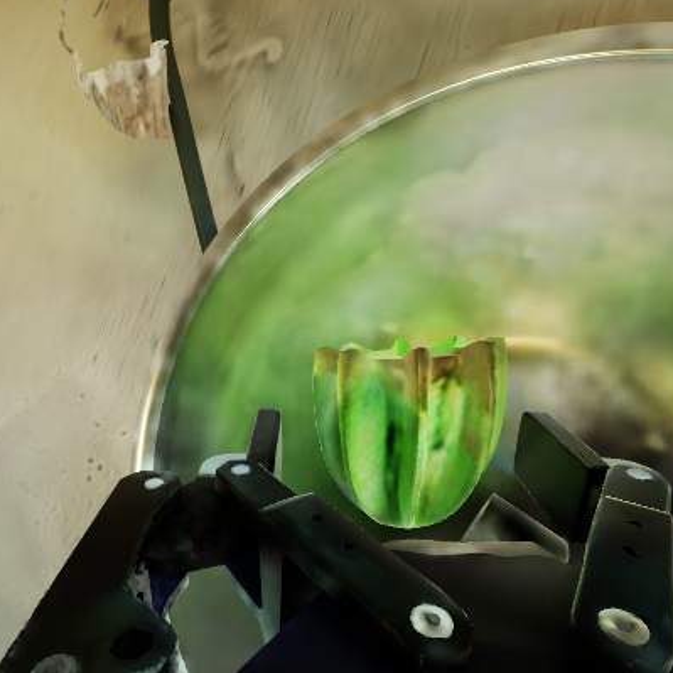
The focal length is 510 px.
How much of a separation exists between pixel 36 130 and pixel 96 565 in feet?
1.017

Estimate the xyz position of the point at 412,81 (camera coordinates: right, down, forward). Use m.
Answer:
(0.017, -0.061, 0.134)

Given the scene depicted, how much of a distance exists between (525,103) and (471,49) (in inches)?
4.08

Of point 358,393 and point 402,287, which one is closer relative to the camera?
point 358,393

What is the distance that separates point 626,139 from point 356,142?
2.57 inches

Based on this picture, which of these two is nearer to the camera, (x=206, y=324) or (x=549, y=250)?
(x=206, y=324)

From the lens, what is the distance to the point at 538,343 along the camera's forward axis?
0.183 m

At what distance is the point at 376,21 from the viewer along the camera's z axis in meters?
0.240

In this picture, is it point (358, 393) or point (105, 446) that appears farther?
point (105, 446)

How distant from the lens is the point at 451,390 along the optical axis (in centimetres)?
14.8

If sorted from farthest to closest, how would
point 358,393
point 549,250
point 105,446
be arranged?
1. point 105,446
2. point 549,250
3. point 358,393

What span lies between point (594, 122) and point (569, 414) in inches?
3.45

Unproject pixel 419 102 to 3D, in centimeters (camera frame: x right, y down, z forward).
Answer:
(1.9, -5.5, 13.3)

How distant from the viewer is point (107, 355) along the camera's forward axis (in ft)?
0.809

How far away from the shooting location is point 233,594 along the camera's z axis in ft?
0.473

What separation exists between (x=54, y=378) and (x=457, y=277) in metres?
0.207

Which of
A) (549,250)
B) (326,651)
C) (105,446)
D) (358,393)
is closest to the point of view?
(326,651)

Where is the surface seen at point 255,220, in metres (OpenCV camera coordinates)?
(-0.023, -0.031, 0.141)

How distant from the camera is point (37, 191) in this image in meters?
0.291

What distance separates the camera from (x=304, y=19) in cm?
25.4

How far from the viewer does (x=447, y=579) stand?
8.5cm

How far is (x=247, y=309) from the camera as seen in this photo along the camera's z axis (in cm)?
15.7

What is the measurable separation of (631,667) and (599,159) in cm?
12.3
